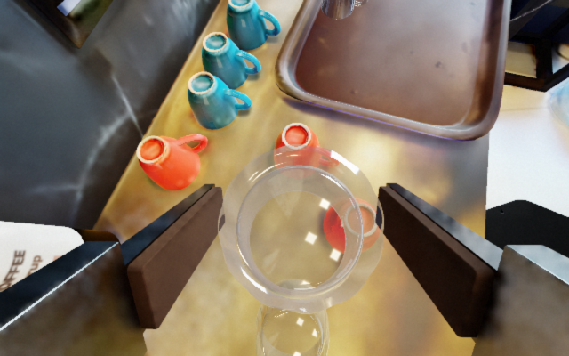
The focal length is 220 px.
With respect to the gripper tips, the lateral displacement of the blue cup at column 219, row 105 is four inches left.
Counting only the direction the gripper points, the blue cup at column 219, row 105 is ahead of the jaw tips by nine inches.
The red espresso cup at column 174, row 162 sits nine inches from the gripper's fingertips.
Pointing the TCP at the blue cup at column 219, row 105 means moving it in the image up.
